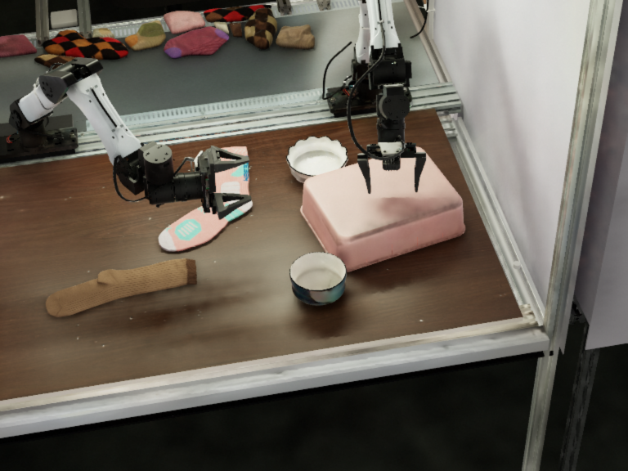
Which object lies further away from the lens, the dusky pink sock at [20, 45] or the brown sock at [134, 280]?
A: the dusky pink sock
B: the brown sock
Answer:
A
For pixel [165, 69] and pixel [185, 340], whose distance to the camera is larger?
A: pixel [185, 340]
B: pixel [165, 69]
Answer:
B
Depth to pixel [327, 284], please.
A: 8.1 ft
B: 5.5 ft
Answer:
A
